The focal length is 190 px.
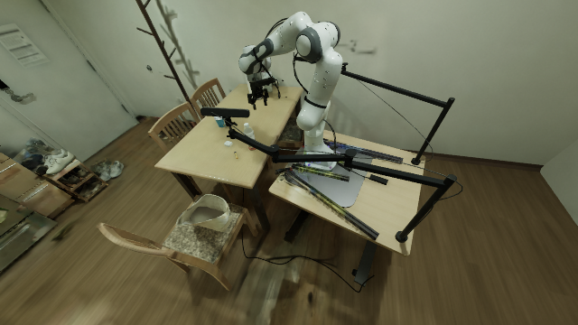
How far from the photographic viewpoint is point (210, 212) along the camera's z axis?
4.647 ft

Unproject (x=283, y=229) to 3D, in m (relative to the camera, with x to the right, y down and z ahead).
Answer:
(-0.054, 0.614, 1.743)

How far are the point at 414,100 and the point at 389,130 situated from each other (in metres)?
0.38

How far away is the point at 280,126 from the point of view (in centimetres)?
154.5

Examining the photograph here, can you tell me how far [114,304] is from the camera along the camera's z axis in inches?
56.73

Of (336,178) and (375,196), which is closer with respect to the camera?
(375,196)

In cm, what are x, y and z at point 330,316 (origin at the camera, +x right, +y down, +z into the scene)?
(27.9, 104.6, 129.7)

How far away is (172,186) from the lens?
86.74 inches

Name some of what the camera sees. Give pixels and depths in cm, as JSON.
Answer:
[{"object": "chair", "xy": [216, 245], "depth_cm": 124.8}, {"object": "white tote bag", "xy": [209, 210], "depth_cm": 142.7}]

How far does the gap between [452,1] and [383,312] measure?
2162 mm

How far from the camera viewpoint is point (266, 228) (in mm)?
1700

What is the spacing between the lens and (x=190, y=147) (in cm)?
145.1

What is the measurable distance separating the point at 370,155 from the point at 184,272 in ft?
5.59

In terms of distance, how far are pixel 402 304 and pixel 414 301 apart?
9.4 cm

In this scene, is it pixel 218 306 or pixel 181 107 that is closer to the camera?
pixel 218 306

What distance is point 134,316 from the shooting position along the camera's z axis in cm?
138.1

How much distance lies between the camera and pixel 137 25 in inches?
79.47

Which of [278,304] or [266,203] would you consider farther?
[266,203]
